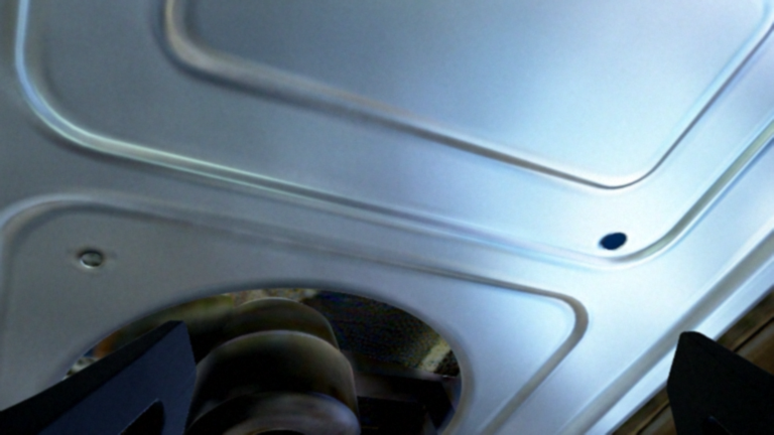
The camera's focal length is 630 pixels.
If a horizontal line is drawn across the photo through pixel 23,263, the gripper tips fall below it.
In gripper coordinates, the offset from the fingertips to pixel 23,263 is 112 mm to the left, 19 mm down and 50 mm forward.
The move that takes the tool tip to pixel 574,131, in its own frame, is 41 mm to the right, 12 mm up and 79 mm forward.
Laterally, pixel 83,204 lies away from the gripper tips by 91 mm to the left.
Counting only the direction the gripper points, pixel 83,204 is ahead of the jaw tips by 51 mm.
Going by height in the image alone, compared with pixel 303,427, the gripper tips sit higher.
